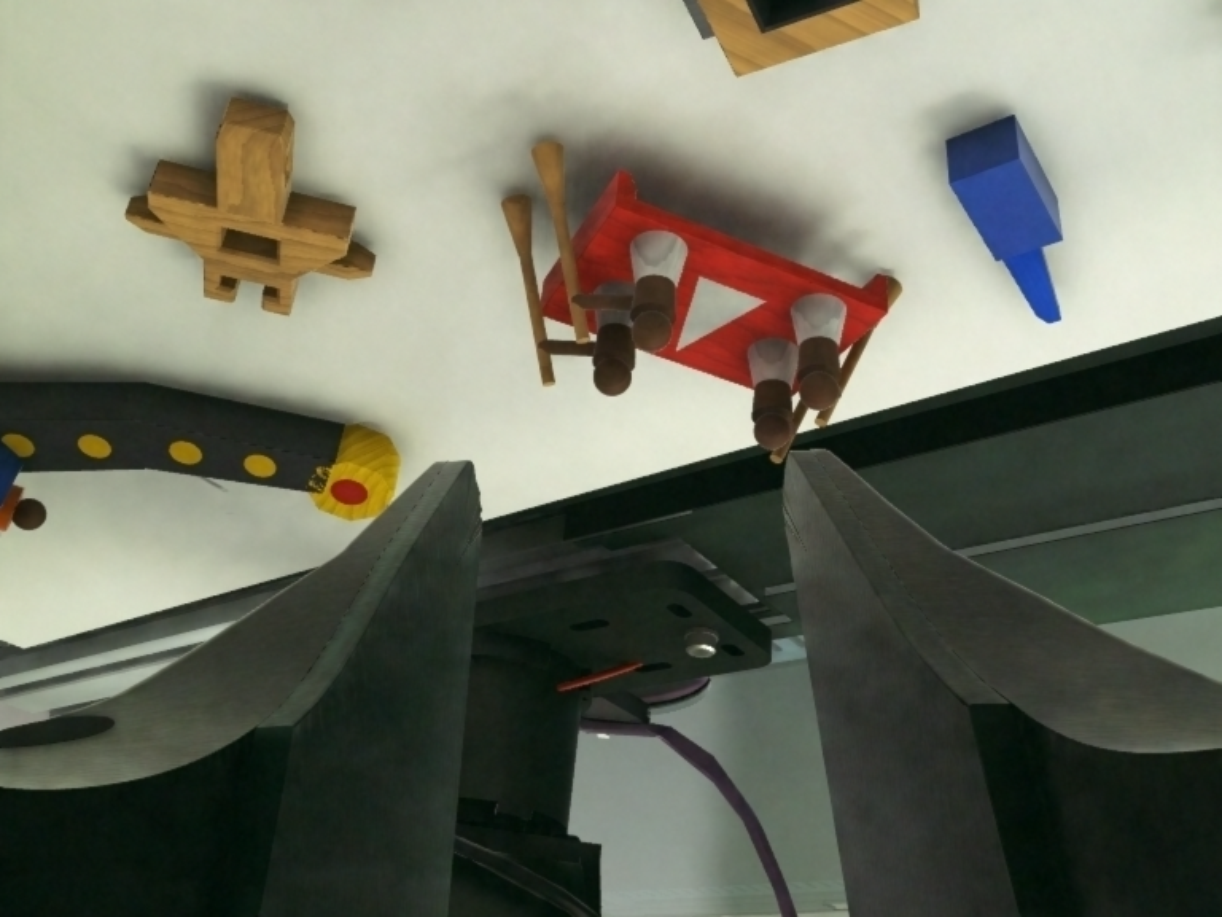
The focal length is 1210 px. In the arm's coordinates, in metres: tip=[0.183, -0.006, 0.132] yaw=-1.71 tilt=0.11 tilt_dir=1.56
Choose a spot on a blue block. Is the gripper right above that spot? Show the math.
Blue block: pixel (1014, 185)
Where the gripper would land: above the picture
Offset right in the picture ≈ 0.066 m
Offset up in the picture ≈ -0.061 m
Picture right, in the arm's axes = (cos(yaw), sin(yaw)) = (cos(-1.71), sin(-1.71)) = (-0.139, -0.990)
Picture up, in the arm's axes = (-sin(yaw), cos(yaw)) = (0.990, -0.139)
Move = offset right × picture right + offset up × picture up = 0.066 × (-0.139, -0.990) + (-0.061) × (0.990, -0.139) = (-0.070, -0.057) m
Goal = tip + move = (0.183, -0.006) + (-0.070, -0.057) = (0.113, -0.063) m
Distance to move = √((-0.070)² + (-0.057)²) = 0.090 m
Lined up (within 0.02 m)? 0.090 ≥ 0.02, so no
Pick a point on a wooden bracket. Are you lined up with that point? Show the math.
Wooden bracket: pixel (245, 238)
Where the gripper would land: above the picture
Offset right in the picture ≈ -0.100 m
Offset up in the picture ≈ -0.091 m
Picture right, in the arm's axes = (cos(yaw), sin(yaw)) = (cos(-1.71), sin(-1.71)) = (-0.139, -0.990)
Picture up, in the arm's axes = (-sin(yaw), cos(yaw)) = (0.990, -0.139)
Move = offset right × picture right + offset up × picture up = -0.100 × (-0.139, -0.990) + (-0.091) × (0.990, -0.139) = (-0.076, 0.112) m
Goal = tip + move = (0.183, -0.006) + (-0.076, 0.112) = (0.107, 0.106) m
Distance to move = √((-0.076)² + 0.112²) = 0.135 m
Lined up (within 0.02 m)? 0.135 ≥ 0.02, so no
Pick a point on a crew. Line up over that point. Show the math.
Crew: pixel (603, 287)
Where the gripper would land: above the picture
Offset right in the picture ≈ -0.015 m
Offset up in the picture ≈ -0.082 m
Picture right, in the arm's axes = (cos(yaw), sin(yaw)) = (cos(-1.71), sin(-1.71)) = (-0.139, -0.990)
Picture up, in the arm's axes = (-sin(yaw), cos(yaw)) = (0.990, -0.139)
Move = offset right × picture right + offset up × picture up = -0.015 × (-0.139, -0.990) + (-0.082) × (0.990, -0.139) = (-0.079, 0.026) m
Goal = tip + move = (0.183, -0.006) + (-0.079, 0.026) = (0.104, 0.020) m
Distance to move = √((-0.079)² + 0.026²) = 0.083 m
Already lined up (within 0.02 m)? 0.083 ≥ 0.02, so no
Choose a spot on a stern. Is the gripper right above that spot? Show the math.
Stern: pixel (51, 437)
Where the gripper would land: above the picture
Offset right in the picture ≈ -0.176 m
Offset up in the picture ≈ -0.162 m
Picture right, in the arm's axes = (cos(yaw), sin(yaw)) = (cos(-1.71), sin(-1.71)) = (-0.139, -0.990)
Picture up, in the arm's axes = (-sin(yaw), cos(yaw)) = (0.990, -0.139)
Move = offset right × picture right + offset up × picture up = -0.176 × (-0.139, -0.990) + (-0.162) × (0.990, -0.139) = (-0.136, 0.197) m
Goal = tip + move = (0.183, -0.006) + (-0.136, 0.197) = (0.047, 0.191) m
Distance to move = √((-0.136)² + 0.197²) = 0.239 m
Lined up (within 0.02 m)? 0.239 ≥ 0.02, so no
